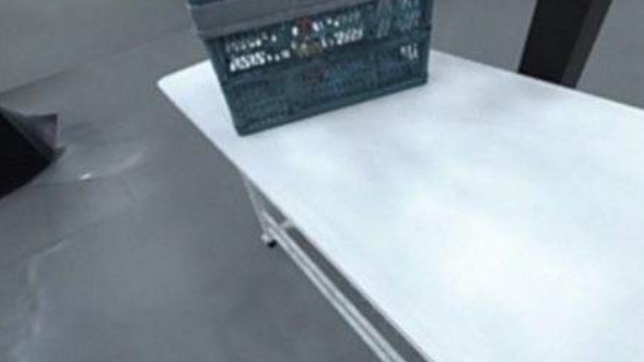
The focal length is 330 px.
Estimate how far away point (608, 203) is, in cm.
44.6
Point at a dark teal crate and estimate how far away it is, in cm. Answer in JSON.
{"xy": [224, 6], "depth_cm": 51.3}
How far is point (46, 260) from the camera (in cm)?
157.1
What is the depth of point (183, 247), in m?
1.521
